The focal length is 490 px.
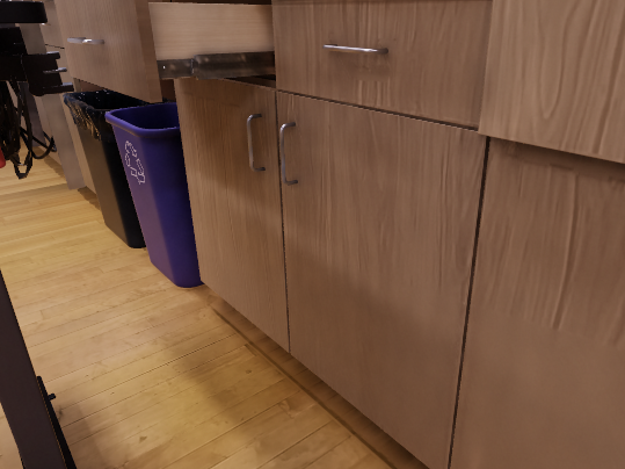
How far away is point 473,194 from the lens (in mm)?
578

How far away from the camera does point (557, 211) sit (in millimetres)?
499

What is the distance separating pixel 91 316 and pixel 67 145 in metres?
0.956

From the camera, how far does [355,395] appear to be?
91.6 centimetres

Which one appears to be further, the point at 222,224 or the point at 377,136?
the point at 222,224

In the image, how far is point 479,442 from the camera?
0.685m

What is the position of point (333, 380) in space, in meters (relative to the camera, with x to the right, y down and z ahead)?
(0.042, 0.287, 0.967)

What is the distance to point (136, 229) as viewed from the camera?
5.887ft

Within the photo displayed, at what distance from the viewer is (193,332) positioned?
1.343m

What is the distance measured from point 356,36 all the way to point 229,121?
0.423m

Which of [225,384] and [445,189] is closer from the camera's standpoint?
[445,189]

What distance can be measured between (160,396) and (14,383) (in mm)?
450

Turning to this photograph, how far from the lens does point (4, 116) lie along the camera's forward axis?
705 millimetres

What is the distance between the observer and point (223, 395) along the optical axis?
1.118m

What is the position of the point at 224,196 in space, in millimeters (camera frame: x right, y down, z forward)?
(-198, -86, 1135)

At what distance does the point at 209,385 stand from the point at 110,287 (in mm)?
611
